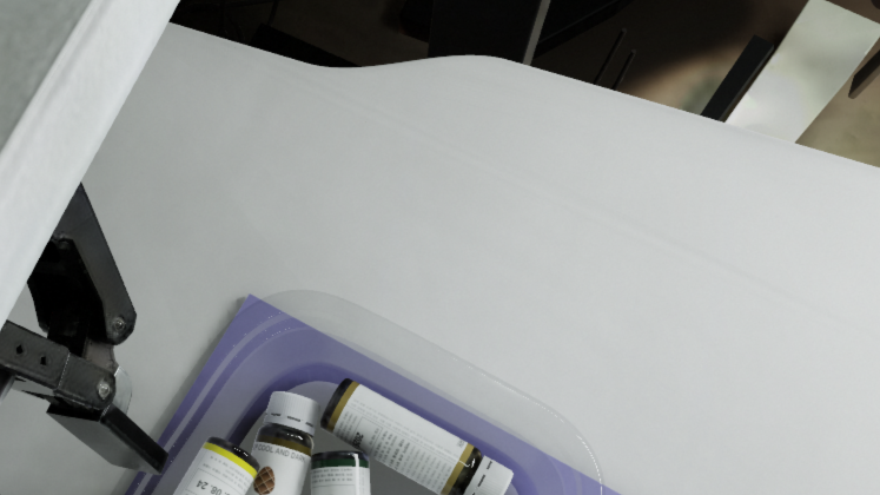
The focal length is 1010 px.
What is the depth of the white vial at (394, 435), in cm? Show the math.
Real span ≈ 6.4 cm
Edge pixels: (329, 400), (471, 478)
Apparent span = sqrt((471 - 329)^2 + (478 - 400)^2) = 162 px
Depth = focal length * real span / apparent span = 1010 * 6.4 / 162 = 39.9 cm
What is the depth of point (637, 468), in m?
0.420
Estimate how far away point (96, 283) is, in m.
0.281
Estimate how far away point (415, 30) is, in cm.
125.8
